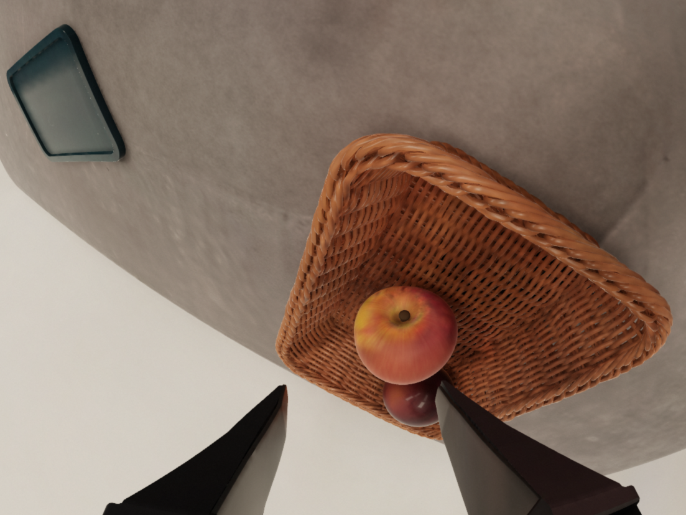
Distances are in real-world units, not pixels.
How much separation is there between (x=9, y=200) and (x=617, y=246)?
44.06 inches

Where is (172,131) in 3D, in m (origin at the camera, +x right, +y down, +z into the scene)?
(-0.148, -0.108, 0.291)

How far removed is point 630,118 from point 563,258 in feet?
0.27

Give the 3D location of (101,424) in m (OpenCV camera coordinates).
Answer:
(-0.376, 0.264, 0.467)

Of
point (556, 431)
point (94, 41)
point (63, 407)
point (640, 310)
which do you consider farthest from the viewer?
point (63, 407)

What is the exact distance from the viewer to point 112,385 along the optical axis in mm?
509

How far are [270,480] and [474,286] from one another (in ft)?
0.62

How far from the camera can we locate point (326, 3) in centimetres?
16.6

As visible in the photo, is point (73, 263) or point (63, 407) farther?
point (73, 263)

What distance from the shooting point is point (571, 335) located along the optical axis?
8.23 inches

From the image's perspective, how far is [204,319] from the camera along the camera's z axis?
588 mm

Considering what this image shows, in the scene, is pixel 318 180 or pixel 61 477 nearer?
pixel 318 180

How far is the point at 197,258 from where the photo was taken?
17.30 inches

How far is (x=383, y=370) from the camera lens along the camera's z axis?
0.767 ft

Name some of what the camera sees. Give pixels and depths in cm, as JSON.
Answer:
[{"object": "brown wicker basket", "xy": [369, 178], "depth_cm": 17.9}, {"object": "dark flat tray", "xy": [49, 91], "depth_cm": 32.9}]

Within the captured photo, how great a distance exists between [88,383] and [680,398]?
2.581 ft

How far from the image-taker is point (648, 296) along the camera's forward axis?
131mm

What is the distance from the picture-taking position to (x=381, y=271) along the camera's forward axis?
0.28 metres
